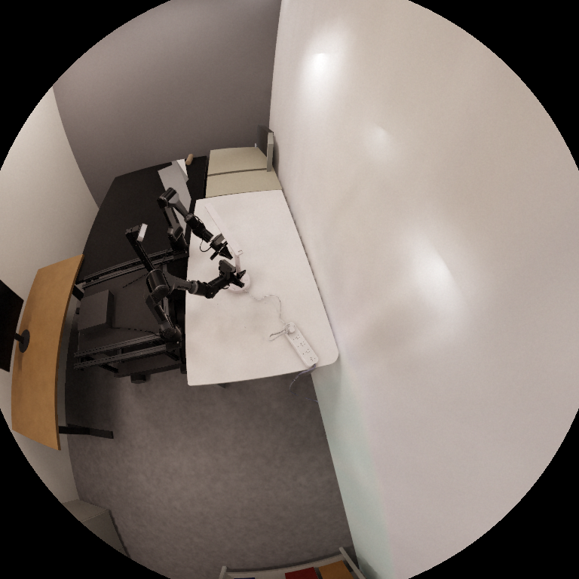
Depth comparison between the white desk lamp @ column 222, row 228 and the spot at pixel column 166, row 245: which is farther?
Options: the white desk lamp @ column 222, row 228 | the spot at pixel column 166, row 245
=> the spot at pixel column 166, row 245
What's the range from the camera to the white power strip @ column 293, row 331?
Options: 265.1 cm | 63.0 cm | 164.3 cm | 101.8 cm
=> 101.8 cm
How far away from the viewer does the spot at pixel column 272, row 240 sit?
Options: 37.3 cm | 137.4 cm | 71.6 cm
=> 137.4 cm
